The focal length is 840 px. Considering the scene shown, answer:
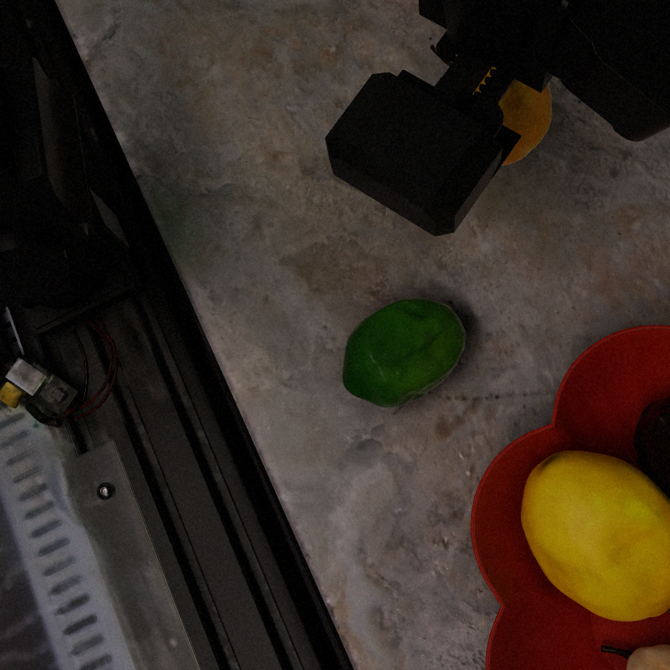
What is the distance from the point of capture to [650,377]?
420 mm

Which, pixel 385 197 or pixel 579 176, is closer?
pixel 385 197

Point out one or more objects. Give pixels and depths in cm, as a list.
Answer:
- large yellow lemon [585,508]: 36.9 cm
- green lime [385,351]: 41.8 cm

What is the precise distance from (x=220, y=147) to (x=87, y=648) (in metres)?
0.293

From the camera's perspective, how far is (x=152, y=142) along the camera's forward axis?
0.516 metres

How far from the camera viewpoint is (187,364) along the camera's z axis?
477 millimetres

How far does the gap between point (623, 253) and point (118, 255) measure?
280mm

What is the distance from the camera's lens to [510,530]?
407mm

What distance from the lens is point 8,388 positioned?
1.534ft

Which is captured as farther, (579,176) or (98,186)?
(98,186)

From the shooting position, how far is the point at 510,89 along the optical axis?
1.282 ft

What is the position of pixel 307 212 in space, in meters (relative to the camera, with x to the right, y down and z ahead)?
(-0.016, -0.071, 0.493)

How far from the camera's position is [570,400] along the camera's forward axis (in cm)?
40.6

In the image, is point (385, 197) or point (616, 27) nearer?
point (616, 27)

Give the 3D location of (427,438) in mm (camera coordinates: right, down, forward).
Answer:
(50, 56, 453)

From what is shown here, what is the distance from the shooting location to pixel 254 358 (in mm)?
475

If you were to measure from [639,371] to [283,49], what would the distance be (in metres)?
0.287

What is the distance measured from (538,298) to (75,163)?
0.251m
